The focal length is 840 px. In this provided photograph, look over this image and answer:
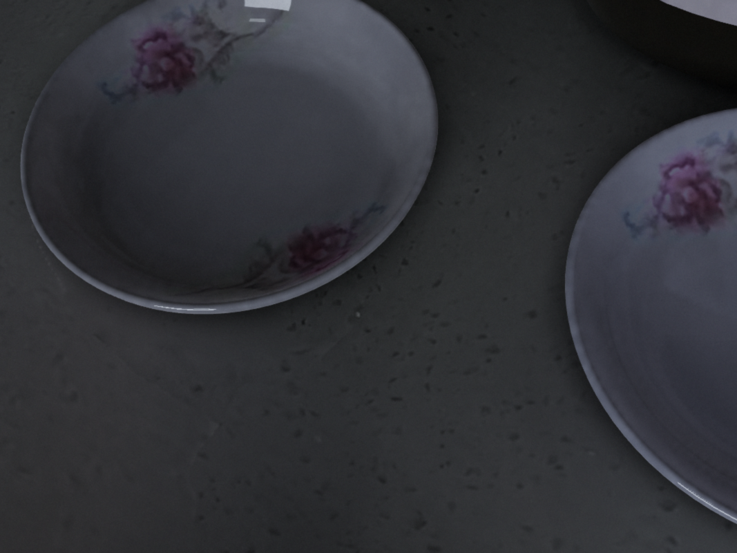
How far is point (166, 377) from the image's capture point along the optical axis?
0.288 metres

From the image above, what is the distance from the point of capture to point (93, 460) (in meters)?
0.275

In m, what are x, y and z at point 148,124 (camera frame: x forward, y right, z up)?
(0.333, -0.087, 0.061)

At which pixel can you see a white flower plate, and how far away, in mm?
[201, 199], 314 mm

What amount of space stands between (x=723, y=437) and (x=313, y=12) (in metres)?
0.220

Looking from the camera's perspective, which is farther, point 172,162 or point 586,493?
point 172,162

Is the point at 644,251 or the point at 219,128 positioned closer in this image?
the point at 644,251

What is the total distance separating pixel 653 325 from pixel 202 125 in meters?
0.185

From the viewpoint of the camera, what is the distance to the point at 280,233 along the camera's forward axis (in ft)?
0.997

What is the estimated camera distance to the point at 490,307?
11.47 inches

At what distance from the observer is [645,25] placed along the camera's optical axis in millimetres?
312

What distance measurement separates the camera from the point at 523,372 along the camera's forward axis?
27.9 centimetres

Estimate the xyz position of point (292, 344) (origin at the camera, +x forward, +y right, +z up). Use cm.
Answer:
(29.0, -2.6, -2.4)

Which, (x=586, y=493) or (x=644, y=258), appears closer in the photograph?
(x=586, y=493)

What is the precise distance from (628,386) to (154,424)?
0.154 metres

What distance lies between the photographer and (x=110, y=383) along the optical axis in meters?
0.288

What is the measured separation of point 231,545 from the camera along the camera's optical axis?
25.8cm

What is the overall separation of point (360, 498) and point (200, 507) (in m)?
0.051
